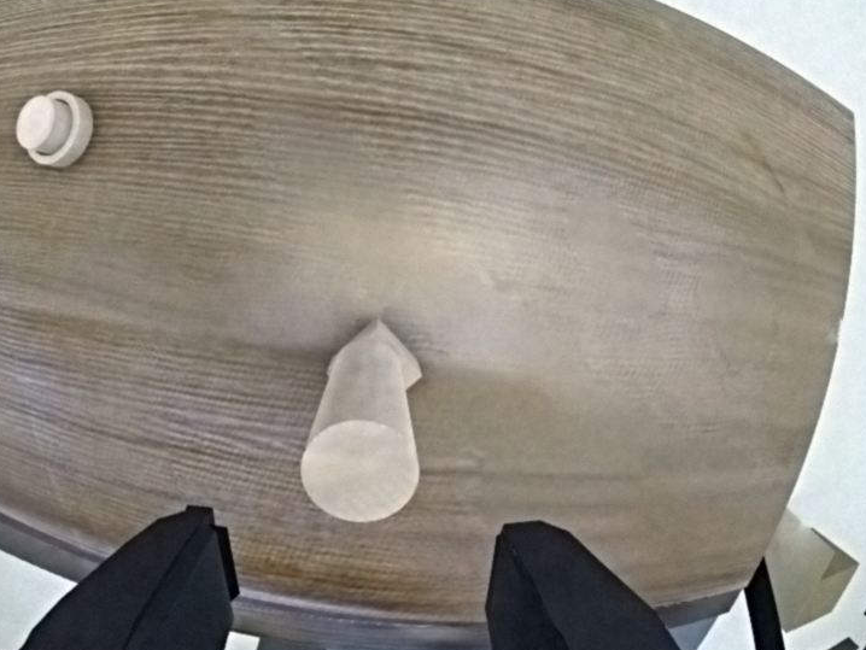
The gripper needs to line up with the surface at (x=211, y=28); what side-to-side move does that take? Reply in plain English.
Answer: The side offset from the fingertips to the surface at (x=211, y=28) works out to 84 mm left.
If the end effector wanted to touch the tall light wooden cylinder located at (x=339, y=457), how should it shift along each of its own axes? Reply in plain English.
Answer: In the end effector's own frame, reaching the tall light wooden cylinder located at (x=339, y=457) takes a move of 6 mm left, 10 mm up and 31 mm forward.
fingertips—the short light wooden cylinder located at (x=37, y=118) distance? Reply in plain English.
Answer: Right now, the short light wooden cylinder located at (x=37, y=118) is 246 mm from the gripper tips.
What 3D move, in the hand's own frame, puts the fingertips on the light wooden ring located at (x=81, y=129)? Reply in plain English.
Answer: Along the gripper's own axes, the light wooden ring located at (x=81, y=129) is offset from the fingertips by 154 mm left, 126 mm up and 137 mm forward.
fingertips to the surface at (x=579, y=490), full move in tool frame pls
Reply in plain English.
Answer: In the gripper's own frame, the offset from the fingertips to the surface at (x=579, y=490) is 121 mm right, 79 mm down and 151 mm forward.
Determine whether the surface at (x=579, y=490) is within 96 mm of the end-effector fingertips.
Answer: No.
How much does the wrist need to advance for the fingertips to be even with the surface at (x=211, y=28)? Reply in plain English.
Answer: Depth-wise, along the approach, the surface at (x=211, y=28) lies in front of the fingers by 148 mm.
